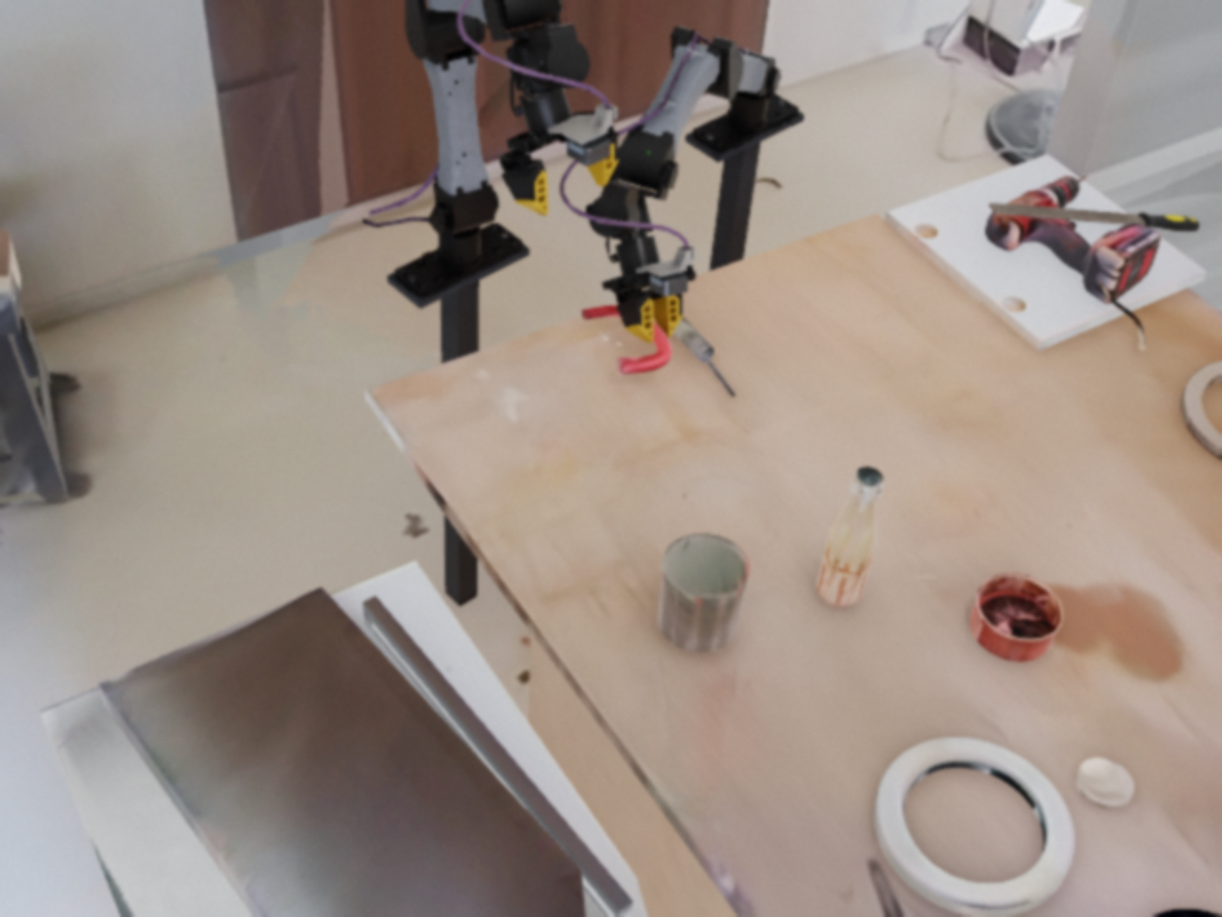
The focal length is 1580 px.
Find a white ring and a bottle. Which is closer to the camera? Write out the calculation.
White ring: pixel (907, 856), depth ≈ 167.8 cm
Bottle: pixel (839, 558), depth ≈ 187.6 cm
Comparison: 167.8 < 187.6
Closer to the camera: white ring
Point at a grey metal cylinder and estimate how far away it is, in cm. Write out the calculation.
Location: (718, 575)
Opposite edges: (686, 651), (713, 535)
Span in the image = √((713 − 686)² + (651 − 535)²) = 119 px
Actual span ≈ 14.1 cm
Depth = focal length × actual span / span in the image = 1580 × 14.1 / 119 = 187.2 cm
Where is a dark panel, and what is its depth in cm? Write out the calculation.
Location: (384, 780)
Opposite edges: (238, 895), (436, 712)
Span in the image = √((436 − 238)² + (895 − 712)²) = 270 px
Actual span ≈ 30.6 cm
Depth = focal length × actual span / span in the image = 1580 × 30.6 / 270 = 179.1 cm
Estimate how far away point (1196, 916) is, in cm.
165.2
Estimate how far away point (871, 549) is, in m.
1.87
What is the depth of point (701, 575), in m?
1.82
